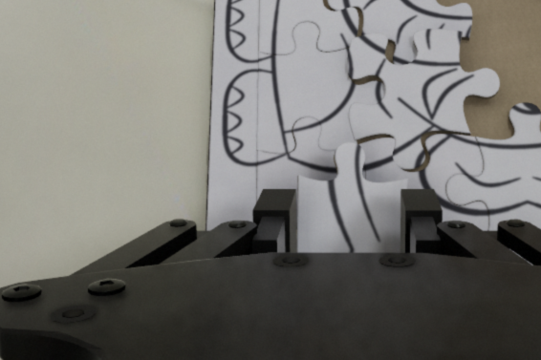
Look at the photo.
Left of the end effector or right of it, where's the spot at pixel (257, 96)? Going by the photo, left.
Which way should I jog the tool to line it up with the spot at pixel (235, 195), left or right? Left, judging by the image.
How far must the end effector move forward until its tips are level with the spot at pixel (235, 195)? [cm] Around 2.8 centimeters forward.
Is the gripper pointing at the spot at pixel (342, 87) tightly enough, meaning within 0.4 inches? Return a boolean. false
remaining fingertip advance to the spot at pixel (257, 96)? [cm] It's 4.2 centimeters.
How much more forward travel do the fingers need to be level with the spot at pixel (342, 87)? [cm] Still 4.1 centimeters.
